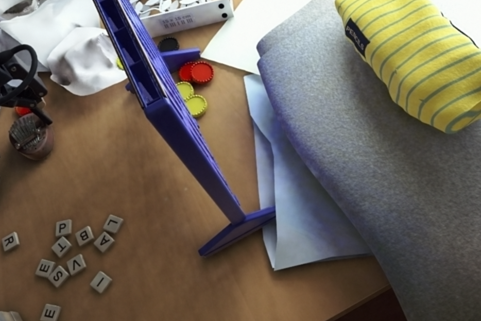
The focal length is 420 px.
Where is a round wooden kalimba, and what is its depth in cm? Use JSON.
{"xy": [41, 144], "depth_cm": 55.0}
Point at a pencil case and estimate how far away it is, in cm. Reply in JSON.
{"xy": [420, 65], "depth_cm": 34.3}
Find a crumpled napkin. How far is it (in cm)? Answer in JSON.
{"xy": [92, 71], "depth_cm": 58.2}
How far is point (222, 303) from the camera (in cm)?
44.3
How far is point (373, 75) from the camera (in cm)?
41.4
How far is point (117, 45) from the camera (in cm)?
27.8
